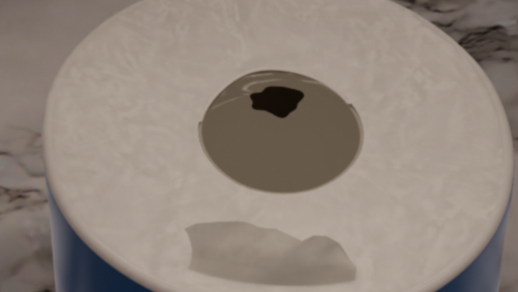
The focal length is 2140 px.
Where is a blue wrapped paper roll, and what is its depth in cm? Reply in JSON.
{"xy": [211, 174], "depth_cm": 50.4}
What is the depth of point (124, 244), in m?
0.488
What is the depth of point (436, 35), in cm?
53.5
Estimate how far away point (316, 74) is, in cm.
52.5
